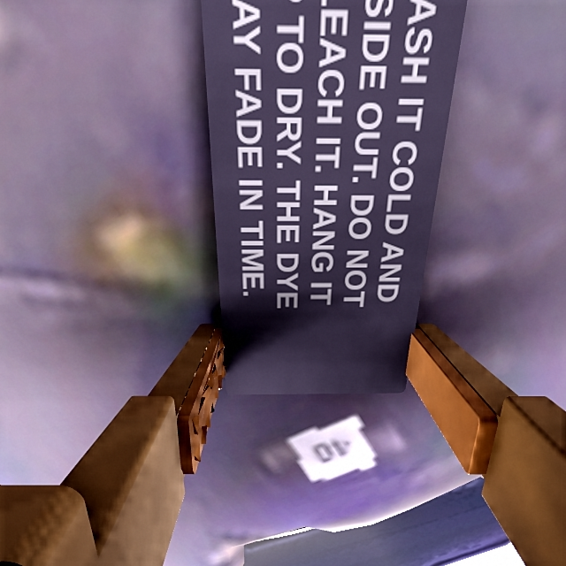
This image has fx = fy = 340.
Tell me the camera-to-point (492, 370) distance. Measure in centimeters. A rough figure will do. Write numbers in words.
Ten centimetres.
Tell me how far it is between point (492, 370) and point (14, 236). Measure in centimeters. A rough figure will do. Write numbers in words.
Thirteen centimetres.
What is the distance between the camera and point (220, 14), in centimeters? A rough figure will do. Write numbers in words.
Six centimetres.
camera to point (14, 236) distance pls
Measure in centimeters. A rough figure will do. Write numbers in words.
Nine centimetres.
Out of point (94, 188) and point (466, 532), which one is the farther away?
Point (466, 532).
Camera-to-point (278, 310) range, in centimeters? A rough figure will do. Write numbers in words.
Eight centimetres.
